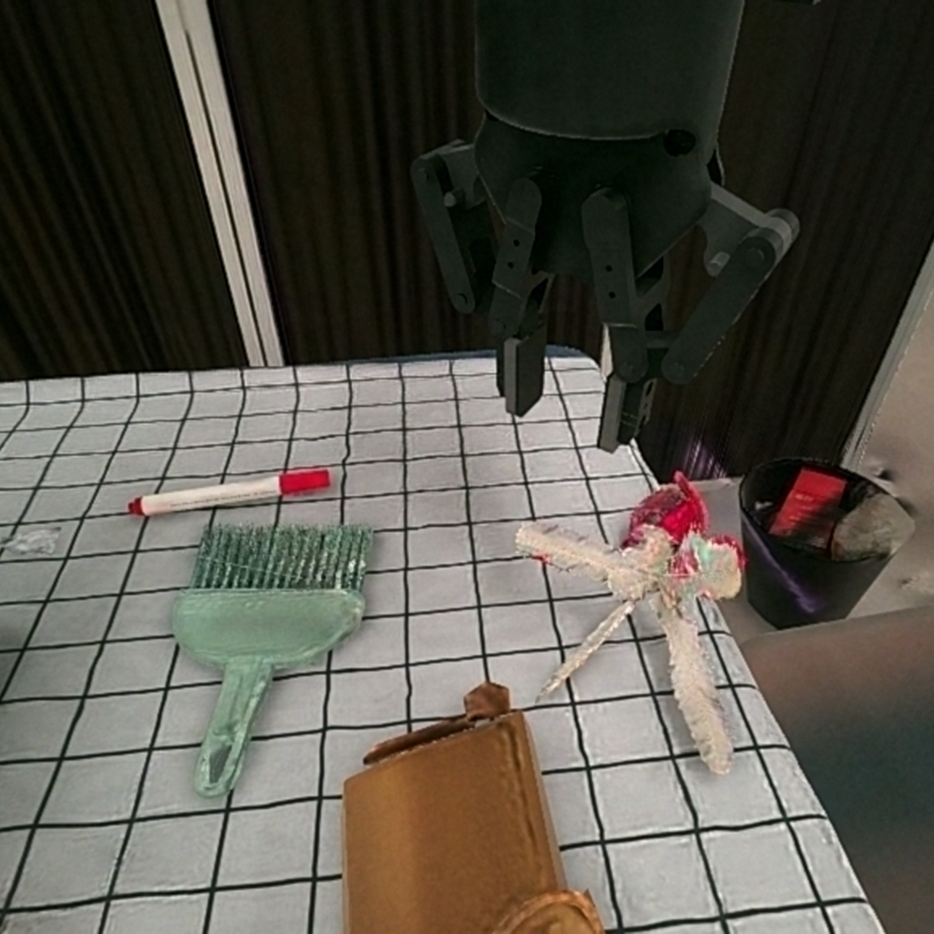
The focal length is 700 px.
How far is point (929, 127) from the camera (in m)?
0.939
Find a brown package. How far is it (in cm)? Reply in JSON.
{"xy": [458, 860], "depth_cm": 29.5}
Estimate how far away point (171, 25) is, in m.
0.699
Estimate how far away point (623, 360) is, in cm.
25.1
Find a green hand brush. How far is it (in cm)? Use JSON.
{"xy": [276, 625], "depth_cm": 43.5}
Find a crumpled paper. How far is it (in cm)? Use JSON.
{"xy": [876, 513], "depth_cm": 103.7}
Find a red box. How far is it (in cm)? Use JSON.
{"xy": [798, 519], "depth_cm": 104.6}
